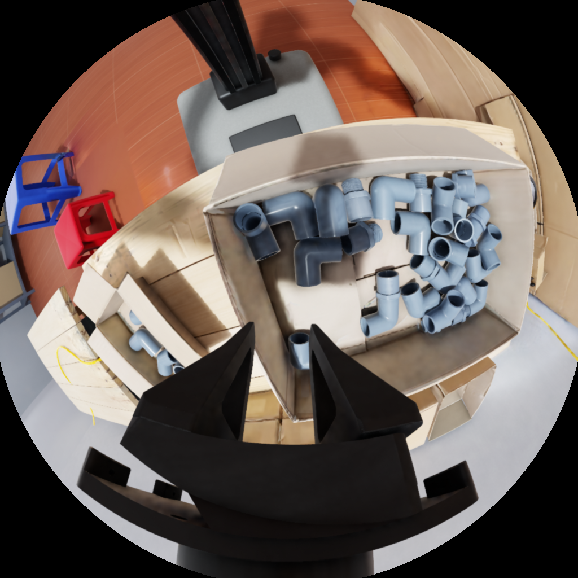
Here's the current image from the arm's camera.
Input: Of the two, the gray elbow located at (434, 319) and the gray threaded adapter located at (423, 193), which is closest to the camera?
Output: gray threaded adapter
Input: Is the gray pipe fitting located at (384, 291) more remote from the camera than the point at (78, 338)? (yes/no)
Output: no
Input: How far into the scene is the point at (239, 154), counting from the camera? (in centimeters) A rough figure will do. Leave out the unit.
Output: 17
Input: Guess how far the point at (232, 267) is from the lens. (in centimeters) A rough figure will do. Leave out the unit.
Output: 15
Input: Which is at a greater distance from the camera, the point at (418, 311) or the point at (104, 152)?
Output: point at (104, 152)
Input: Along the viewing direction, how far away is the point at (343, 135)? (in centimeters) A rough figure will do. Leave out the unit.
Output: 15
